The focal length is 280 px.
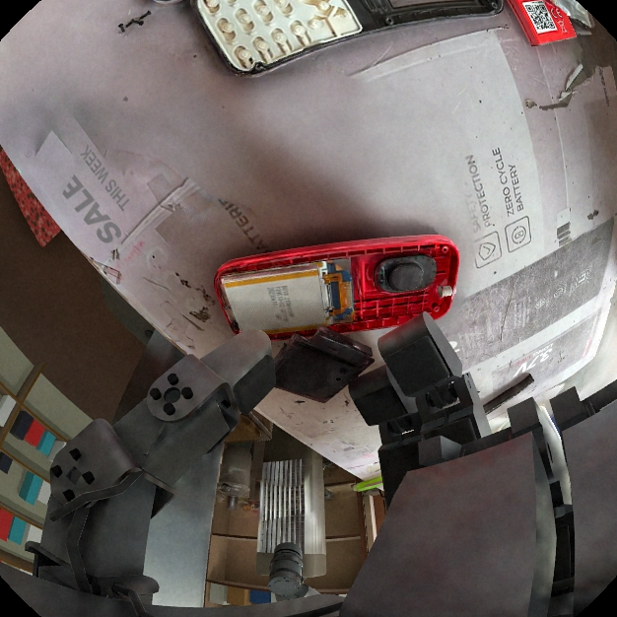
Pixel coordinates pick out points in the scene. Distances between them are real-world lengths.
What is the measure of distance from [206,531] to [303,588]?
257 millimetres

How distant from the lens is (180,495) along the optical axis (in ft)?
0.89

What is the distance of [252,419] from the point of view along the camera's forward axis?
3.361ft

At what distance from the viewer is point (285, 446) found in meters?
1.50

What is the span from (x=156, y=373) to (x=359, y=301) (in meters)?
0.35

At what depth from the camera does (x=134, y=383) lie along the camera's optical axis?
1.259ft

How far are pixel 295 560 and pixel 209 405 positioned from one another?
21.26 inches

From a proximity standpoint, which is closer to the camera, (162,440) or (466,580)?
(466,580)

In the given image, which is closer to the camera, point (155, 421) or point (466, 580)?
point (466, 580)

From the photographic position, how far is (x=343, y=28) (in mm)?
61

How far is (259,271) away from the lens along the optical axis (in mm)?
120

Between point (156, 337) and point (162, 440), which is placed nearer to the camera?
point (162, 440)

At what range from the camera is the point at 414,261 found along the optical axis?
4.64 inches

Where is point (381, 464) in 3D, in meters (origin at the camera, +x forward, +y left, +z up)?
(0.117, -0.035, -0.075)

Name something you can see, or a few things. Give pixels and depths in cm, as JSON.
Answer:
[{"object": "black rectangular slab", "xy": [318, 377], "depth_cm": 13.1}, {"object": "black phone", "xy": [377, 13], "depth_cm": 5.8}]

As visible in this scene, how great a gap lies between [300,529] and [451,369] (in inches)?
57.35

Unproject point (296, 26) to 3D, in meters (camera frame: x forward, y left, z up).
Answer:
(0.061, 0.004, 0.096)

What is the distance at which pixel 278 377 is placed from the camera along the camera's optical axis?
5.13 inches
